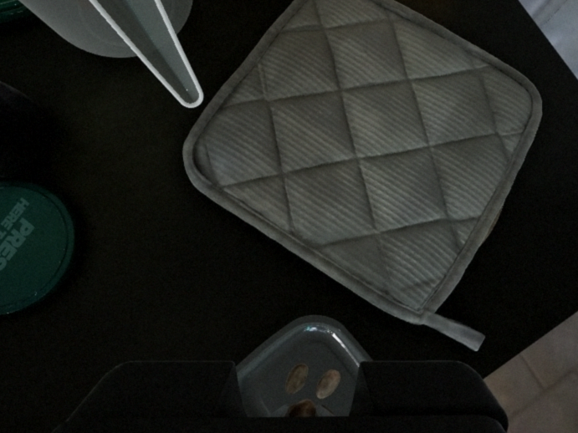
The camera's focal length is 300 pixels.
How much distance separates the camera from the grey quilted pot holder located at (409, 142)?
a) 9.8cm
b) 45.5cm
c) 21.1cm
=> c
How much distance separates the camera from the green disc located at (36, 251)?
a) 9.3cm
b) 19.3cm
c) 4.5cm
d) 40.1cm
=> b
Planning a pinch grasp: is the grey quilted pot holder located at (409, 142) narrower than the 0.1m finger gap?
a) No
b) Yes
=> a
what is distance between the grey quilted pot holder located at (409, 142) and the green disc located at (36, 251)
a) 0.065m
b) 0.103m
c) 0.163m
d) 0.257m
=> d
